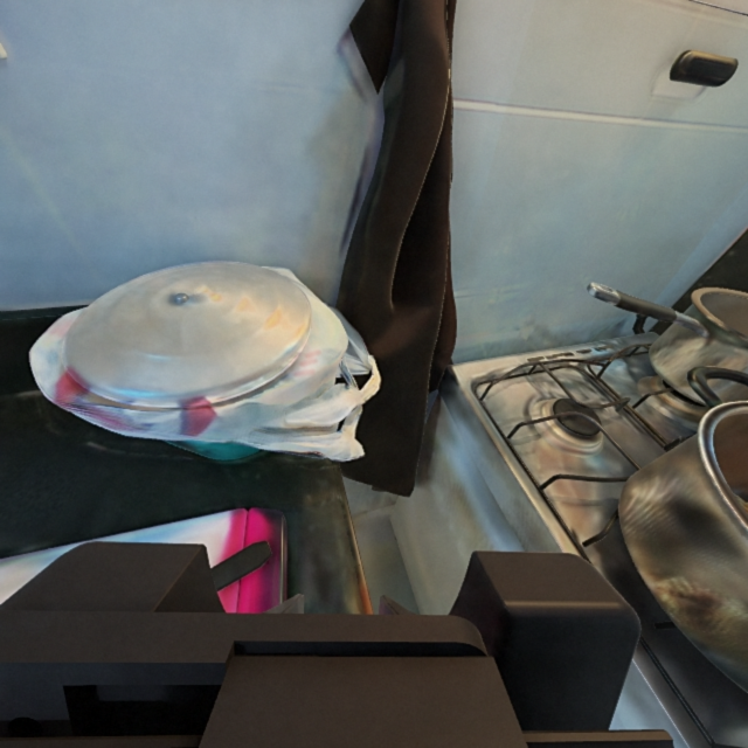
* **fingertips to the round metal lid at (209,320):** 202 millimeters
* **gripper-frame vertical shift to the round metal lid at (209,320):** 122 millimeters up
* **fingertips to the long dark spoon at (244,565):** 147 millimeters
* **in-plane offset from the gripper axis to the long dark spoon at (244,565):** 86 millimeters left / 72 millimeters down
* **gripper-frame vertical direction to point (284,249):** up
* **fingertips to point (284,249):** 352 millimeters
